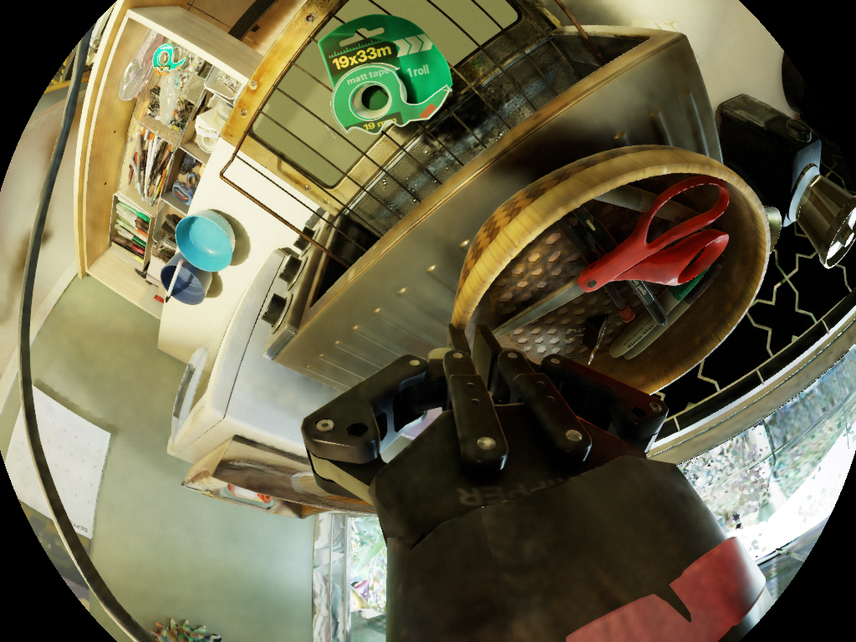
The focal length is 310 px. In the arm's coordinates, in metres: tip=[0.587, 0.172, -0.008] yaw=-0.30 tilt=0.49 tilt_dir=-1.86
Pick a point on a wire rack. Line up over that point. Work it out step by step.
Wire rack: at (240, 191)
Going straight down, the gripper lands at: (460, 305)
Gap right in the image ≈ -0.198 m
Gap up in the image ≈ 0.026 m
Image right, in the arm's axes = (cos(yaw), sin(yaw)) = (cos(-0.30), sin(-0.30)) = (0.955, -0.296)
Image up, in the arm's axes = (-sin(yaw), cos(yaw)) = (0.296, 0.955)
Move = gap right · image right + gap up · image up = -0.198 · (0.955, -0.296) + 0.026 · (0.296, 0.955) = (-0.181, 0.083) m
Target = tip + move = (0.587, 0.172) + (-0.181, 0.083) = (0.406, 0.255) m
Distance to move = √((-0.181)² + 0.083²) = 0.199 m
Lined up already (within 0.02 m)? 0.199 ≥ 0.02, so no
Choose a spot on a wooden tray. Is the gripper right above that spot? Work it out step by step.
Wooden tray: at (263, 471)
Going straight down, the gripper lands at: (460, 305)
Gap right in the image ≈ -0.209 m
Gap up in the image ≈ -0.223 m
Image right, in the arm's axes = (cos(yaw), sin(yaw)) = (cos(-0.30), sin(-0.30)) = (0.955, -0.296)
Image up, in the arm's axes = (-sin(yaw), cos(yaw)) = (0.296, 0.955)
Move = gap right · image right + gap up · image up = -0.209 · (0.955, -0.296) + (-0.223) · (0.296, 0.955) = (-0.266, -0.151) m
Target = tip + move = (0.587, 0.172) + (-0.266, -0.151) = (0.321, 0.021) m
Distance to move = √((-0.266)² + (-0.151)²) = 0.306 m
Lined up (within 0.02 m)? 0.306 ≥ 0.02, so no
